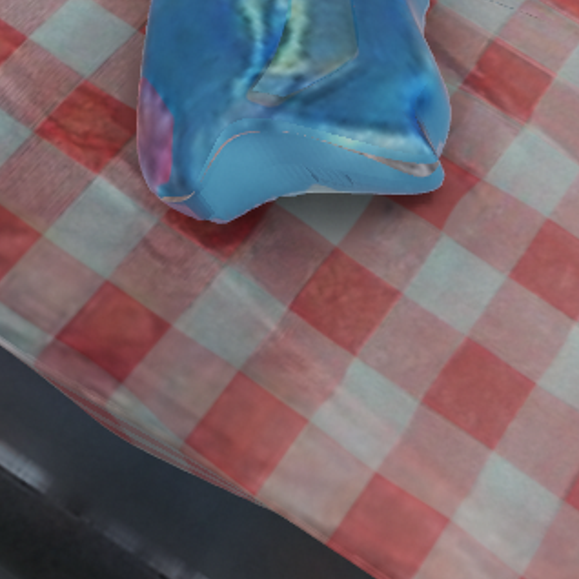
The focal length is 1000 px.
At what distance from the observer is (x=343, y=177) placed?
1.227 ft

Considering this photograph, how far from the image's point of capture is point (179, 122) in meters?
0.366

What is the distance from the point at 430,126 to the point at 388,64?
0.031 metres

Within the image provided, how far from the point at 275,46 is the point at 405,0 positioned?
5.9 cm

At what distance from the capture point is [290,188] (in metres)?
0.385

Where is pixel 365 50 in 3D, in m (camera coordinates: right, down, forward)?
(0.028, -0.089, 0.367)

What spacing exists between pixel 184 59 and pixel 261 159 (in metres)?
0.048

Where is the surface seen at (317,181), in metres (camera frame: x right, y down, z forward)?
(0.011, -0.041, 0.379)

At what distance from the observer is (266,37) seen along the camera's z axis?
36.5 cm

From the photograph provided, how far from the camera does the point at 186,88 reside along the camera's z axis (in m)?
0.368

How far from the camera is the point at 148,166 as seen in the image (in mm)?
378

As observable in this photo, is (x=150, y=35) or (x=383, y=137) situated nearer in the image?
(x=383, y=137)

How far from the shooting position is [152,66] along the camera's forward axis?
0.383 meters

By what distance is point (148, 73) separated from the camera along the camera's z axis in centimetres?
38.4

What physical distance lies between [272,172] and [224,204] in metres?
0.022
